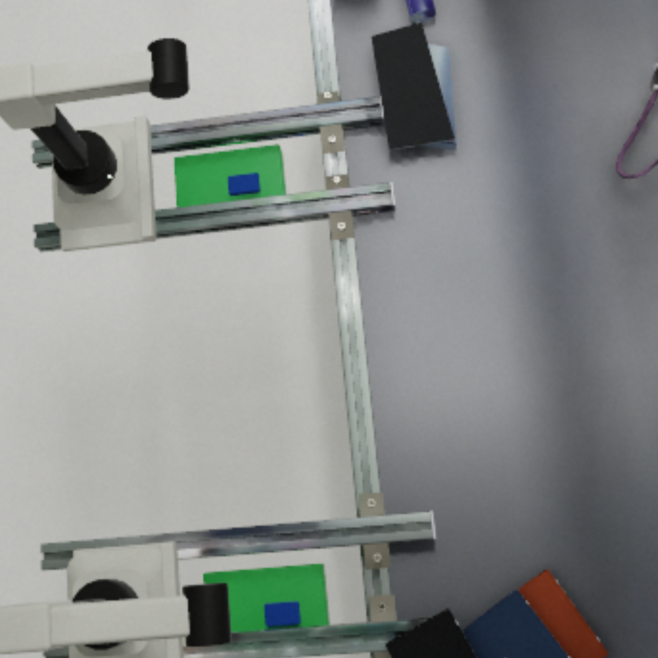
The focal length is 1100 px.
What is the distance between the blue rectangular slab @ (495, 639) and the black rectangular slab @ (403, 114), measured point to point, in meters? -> around 0.61 m
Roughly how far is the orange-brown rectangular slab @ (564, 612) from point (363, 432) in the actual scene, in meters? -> around 0.29 m
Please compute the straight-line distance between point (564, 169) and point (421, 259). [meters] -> around 0.21 m
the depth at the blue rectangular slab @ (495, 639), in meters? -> around 1.24 m
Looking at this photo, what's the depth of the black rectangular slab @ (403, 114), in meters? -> around 1.36 m
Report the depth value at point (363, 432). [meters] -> around 1.33 m
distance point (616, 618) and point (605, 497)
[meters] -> around 0.13 m
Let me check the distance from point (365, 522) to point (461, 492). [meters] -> around 0.12 m
